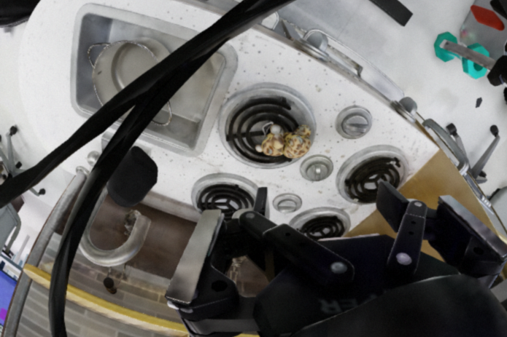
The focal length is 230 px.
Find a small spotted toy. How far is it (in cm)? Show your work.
Location: (288, 145)
Opposite edges: (264, 138), (310, 143)
Size in the image = √((310 - 264)² + (143 - 138)²) = 46 px
Physical size ≈ 5.6 cm
Depth = focal length · physical size / size in the image = 230 · 5.6 / 46 = 28.0 cm
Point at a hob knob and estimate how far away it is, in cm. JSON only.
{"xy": [359, 127], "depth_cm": 28.7}
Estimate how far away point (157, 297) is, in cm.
29.3
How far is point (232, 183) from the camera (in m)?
0.363
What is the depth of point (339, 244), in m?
0.093
